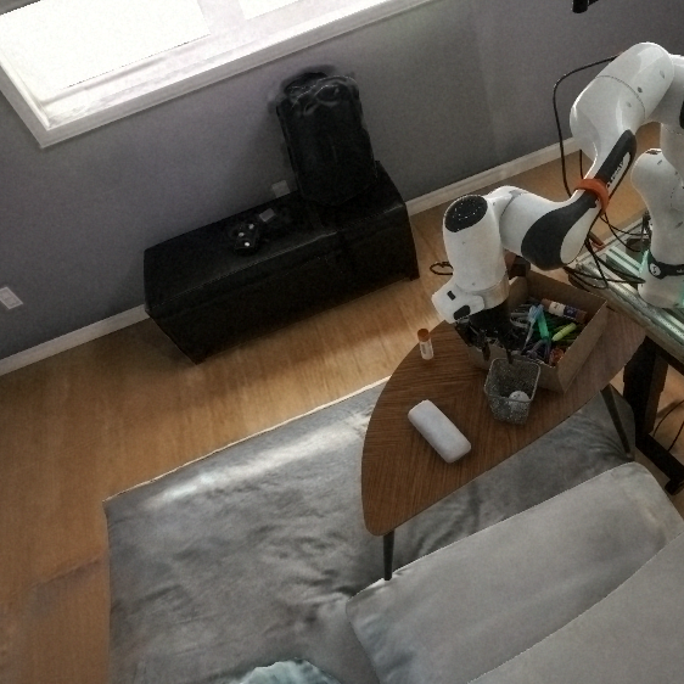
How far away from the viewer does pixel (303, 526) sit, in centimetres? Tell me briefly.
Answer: 175 cm or so.
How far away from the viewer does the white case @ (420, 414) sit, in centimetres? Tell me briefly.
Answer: 128 cm or so.
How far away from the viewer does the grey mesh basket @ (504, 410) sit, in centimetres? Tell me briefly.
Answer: 127 cm or so.
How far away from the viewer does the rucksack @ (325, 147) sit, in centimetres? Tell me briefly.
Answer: 250 cm or so.
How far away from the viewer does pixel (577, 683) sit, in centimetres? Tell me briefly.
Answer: 110 cm or so.
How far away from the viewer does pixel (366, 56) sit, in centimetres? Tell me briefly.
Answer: 261 cm or so.
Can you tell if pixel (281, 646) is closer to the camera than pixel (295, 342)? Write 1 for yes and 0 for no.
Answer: 1
